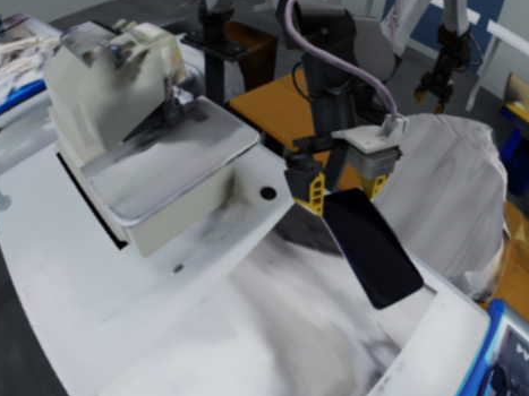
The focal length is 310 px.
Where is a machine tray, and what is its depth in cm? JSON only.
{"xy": [146, 172], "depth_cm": 37.3}
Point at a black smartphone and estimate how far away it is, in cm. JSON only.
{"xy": [344, 217], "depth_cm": 36.3}
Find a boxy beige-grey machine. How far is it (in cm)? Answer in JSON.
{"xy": [133, 62], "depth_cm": 31.6}
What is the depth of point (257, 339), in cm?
32.3
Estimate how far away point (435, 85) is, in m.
0.674
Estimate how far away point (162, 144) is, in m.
0.408
